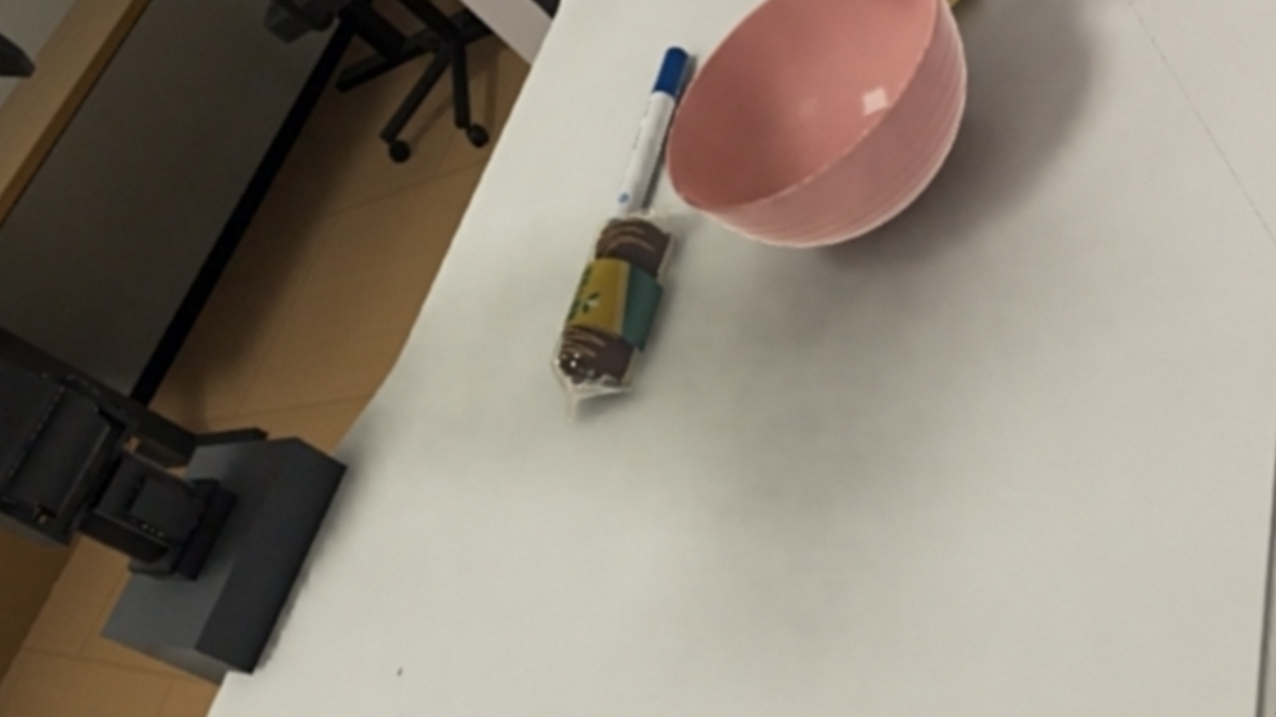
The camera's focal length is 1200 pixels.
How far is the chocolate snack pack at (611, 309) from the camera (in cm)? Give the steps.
Real size ≈ 4.4 cm
Opposite edges: (574, 297), (652, 323)
Size in the image = √((652 - 574)² + (323 - 297)²) = 82 px
Distance from the camera = focal length · real size / size in the image = 1200 · 4.4 / 82 = 64.4 cm
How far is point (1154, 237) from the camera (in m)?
0.458
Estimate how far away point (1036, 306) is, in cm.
47.7
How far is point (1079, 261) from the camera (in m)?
0.475
